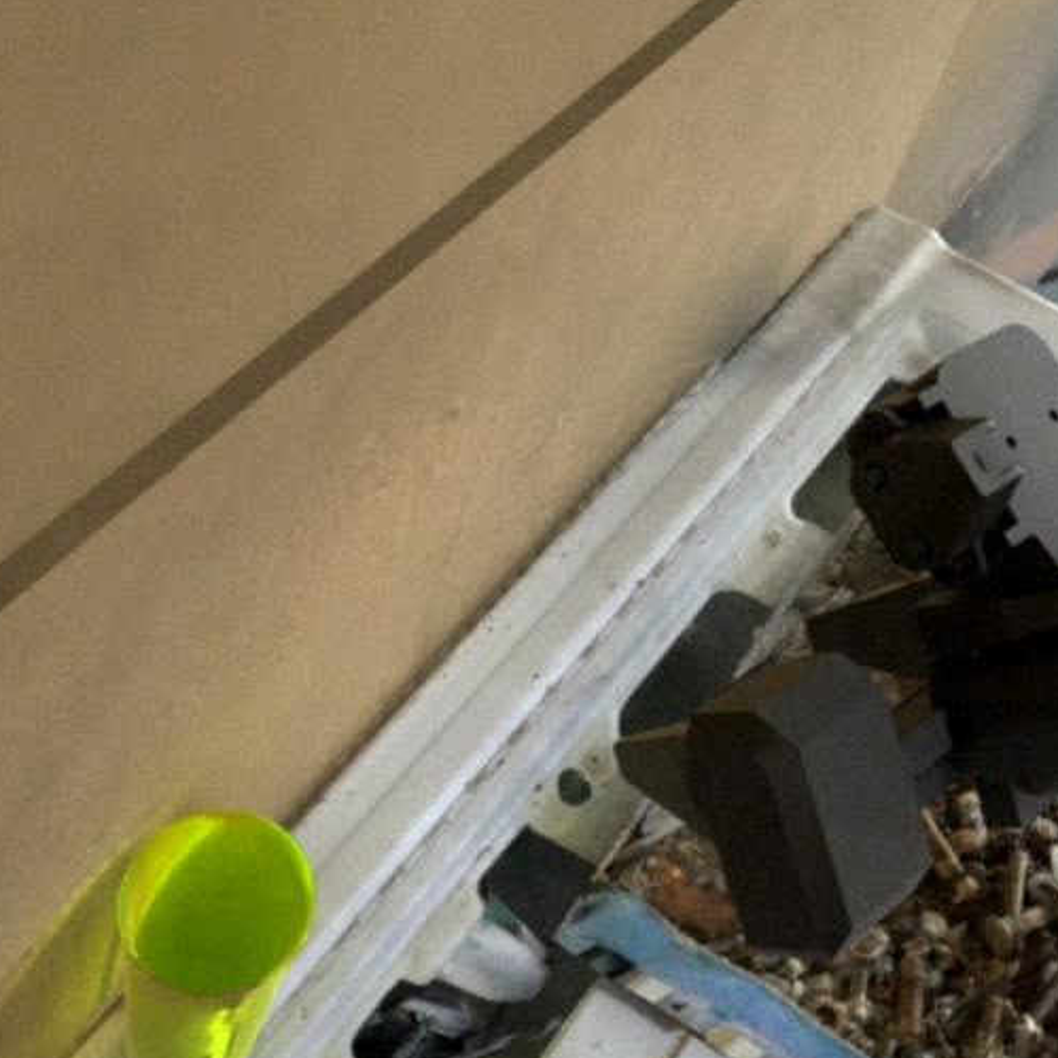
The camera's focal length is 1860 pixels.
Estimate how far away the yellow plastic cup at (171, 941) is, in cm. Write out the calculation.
Actual size: about 6.8 cm
Edge pixels: (116, 914), (275, 993)
Apparent size = sqrt((275 - 116)^2 + (993 - 914)^2) = 178 px
Distance = focal length * actual size / apparent size = 1860 * 6.8 / 178 = 71.1 cm
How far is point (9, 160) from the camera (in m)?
0.418
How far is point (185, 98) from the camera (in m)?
0.467
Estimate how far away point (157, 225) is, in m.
0.492
